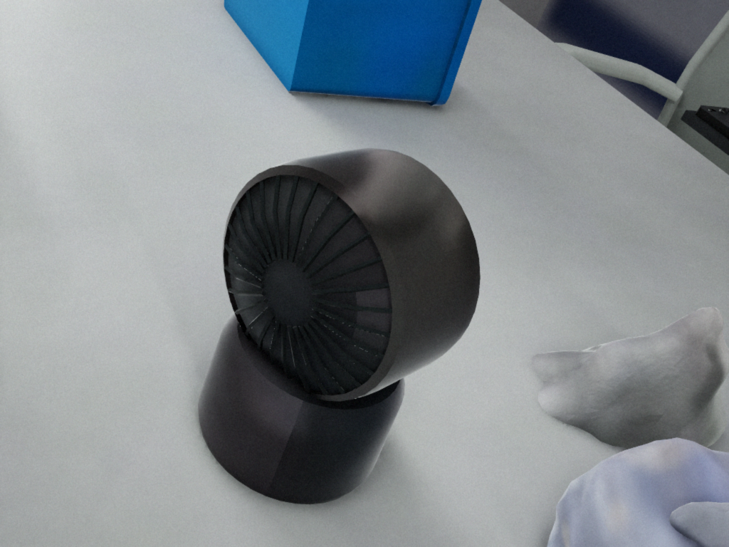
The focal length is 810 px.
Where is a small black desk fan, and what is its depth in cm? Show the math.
Location: (282, 416)
Opposite edges: (314, 504), (369, 148)
Size in pixels = sqrt((369 - 314)^2 + (504 - 148)^2) = 360 px
Actual size: about 14.3 cm
Depth = focal length * actual size / size in pixels = 810 * 14.3 / 360 = 32.2 cm
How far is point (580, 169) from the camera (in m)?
0.699
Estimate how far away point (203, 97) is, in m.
0.576
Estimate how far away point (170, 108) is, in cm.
54.7
